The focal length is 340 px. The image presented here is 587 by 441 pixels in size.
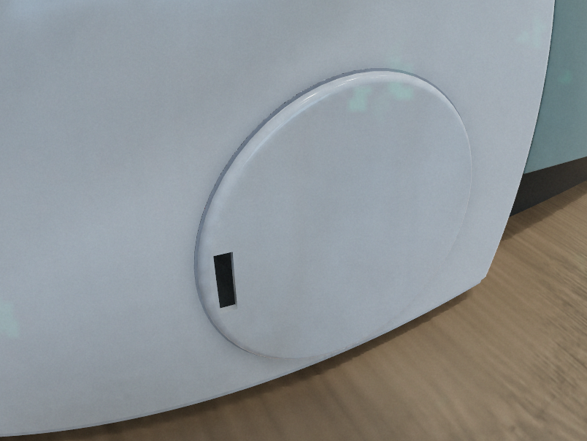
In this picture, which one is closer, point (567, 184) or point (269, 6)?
point (269, 6)

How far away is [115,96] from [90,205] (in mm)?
25

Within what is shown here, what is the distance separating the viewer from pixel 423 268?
13.4 cm

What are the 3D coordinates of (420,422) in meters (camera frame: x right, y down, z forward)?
(0.057, 0.091, 0.127)

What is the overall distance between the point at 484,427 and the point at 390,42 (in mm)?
161

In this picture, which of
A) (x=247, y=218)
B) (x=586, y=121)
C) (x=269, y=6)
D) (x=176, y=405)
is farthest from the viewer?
(x=586, y=121)

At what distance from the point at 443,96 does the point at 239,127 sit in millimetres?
65

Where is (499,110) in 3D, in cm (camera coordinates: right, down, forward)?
(8.3, -4.4, 11.5)

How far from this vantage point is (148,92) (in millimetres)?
61

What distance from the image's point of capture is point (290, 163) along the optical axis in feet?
0.267

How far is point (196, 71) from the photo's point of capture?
6.3 centimetres

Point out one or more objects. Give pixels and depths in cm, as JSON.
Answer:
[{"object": "washing machine filter cover", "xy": [392, 204], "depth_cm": 10.5}]

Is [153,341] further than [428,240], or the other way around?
[428,240]

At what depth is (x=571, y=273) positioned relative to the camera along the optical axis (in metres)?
0.213

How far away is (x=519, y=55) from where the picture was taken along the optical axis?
106 millimetres

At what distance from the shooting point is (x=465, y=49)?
0.302 ft

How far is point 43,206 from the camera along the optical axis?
0.061m

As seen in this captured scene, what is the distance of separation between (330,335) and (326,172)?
0.069 meters
